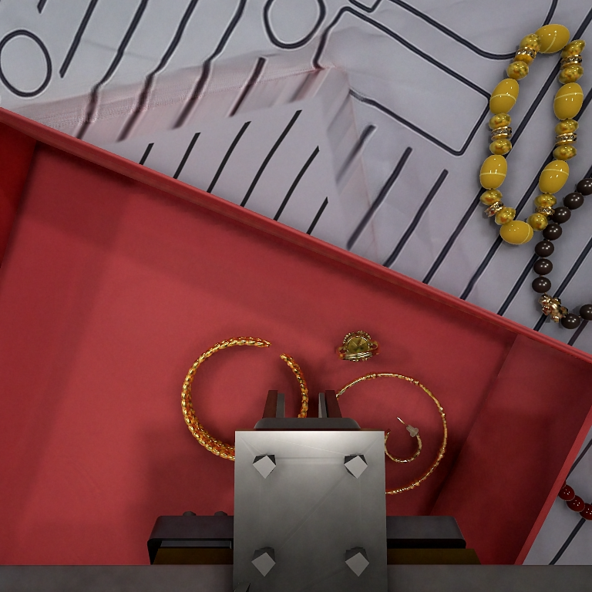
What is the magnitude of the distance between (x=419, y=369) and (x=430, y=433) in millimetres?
33

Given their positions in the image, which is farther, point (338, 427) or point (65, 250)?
point (65, 250)

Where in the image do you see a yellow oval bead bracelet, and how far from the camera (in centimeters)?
[506,96], 15.7 centimeters

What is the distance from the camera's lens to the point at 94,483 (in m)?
0.187

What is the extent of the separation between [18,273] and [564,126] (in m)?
0.254

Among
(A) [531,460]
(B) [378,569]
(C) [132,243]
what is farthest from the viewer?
(C) [132,243]

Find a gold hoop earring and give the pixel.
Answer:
[401, 460]

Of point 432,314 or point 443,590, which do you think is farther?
point 432,314

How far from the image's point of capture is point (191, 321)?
176 mm

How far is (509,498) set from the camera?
145mm

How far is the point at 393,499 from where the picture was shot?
0.608 feet

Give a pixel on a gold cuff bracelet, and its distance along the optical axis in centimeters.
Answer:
[212,444], 17.7 centimeters

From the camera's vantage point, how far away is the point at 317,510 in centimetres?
6.6

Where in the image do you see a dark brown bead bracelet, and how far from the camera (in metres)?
(556, 230), 0.165 metres

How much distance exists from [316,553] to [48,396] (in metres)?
0.171

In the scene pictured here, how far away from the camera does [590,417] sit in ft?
0.413

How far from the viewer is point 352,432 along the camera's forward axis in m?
0.068

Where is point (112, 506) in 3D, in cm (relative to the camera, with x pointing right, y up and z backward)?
(-9.3, -10.6, -18.9)

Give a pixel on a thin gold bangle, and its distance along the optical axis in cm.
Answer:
[441, 412], 17.6 cm

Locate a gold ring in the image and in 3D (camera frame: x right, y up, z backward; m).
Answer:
(354, 344), at (0.027, -0.023, -0.171)

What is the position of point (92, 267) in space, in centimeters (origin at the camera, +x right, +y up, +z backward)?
(-9.5, 1.3, -17.4)

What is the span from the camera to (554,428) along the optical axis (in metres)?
0.137

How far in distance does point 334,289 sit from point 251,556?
12.1cm
